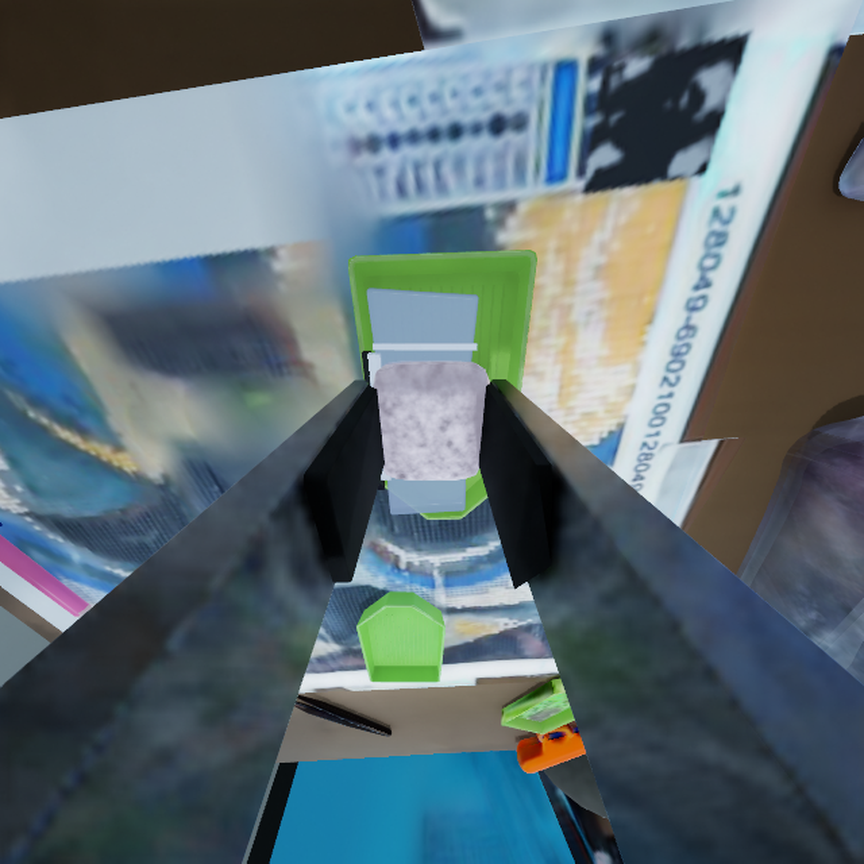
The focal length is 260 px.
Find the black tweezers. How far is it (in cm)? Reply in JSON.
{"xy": [338, 716], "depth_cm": 21.5}
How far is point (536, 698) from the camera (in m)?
0.199
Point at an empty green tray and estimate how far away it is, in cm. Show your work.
Pixel: (390, 623)
Endpoints: (359, 637), (444, 637)
Apparent span = 444 - 359 = 85 px
True span: about 5.0 cm
Depth = focal length * true span / apparent span = 260 * 5.0 / 85 = 15.3 cm
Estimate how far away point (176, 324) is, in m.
0.081
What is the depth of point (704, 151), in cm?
6.3
